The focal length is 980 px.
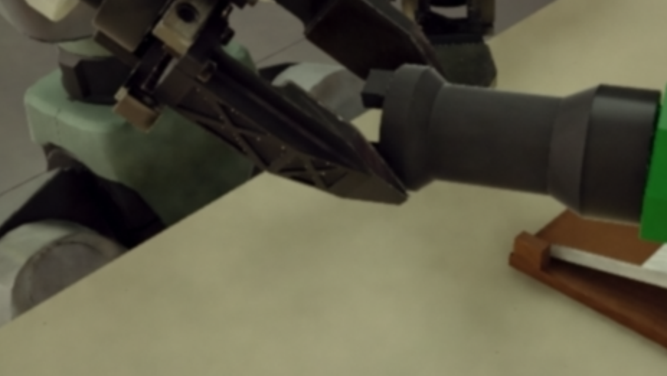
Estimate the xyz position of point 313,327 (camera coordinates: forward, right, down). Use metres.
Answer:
(0.384, -0.008, 0.055)

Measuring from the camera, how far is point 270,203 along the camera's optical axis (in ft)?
1.484

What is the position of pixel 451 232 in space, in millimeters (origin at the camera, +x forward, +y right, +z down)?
(427, 52, 20)

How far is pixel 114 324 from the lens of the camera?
393 millimetres

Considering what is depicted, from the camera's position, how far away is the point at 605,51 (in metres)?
0.554

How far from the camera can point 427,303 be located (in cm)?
39.2

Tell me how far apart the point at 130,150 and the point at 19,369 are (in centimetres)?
24.3

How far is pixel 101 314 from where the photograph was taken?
1.307ft

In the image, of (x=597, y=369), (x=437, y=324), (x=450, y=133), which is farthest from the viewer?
(x=437, y=324)

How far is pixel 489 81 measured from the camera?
0.366 m

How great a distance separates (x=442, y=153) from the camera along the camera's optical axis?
11.37 inches

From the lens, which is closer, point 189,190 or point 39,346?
point 39,346

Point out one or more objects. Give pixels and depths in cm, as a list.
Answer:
- rook [546, 136]: 27.7 cm

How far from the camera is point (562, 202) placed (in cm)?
28.3

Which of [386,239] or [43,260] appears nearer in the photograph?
[386,239]

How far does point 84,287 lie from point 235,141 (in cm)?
16.1

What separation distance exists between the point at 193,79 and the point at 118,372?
0.151m

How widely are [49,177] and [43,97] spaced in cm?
5.3
